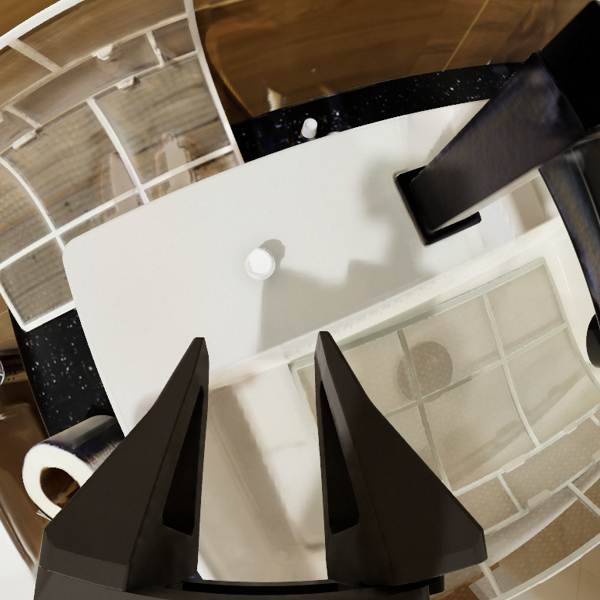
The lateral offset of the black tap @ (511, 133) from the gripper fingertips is 8.5cm right.
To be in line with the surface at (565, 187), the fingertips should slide 9.8cm right.
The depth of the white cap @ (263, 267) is 16.2cm.
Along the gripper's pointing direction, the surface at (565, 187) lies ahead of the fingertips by 1.3cm.
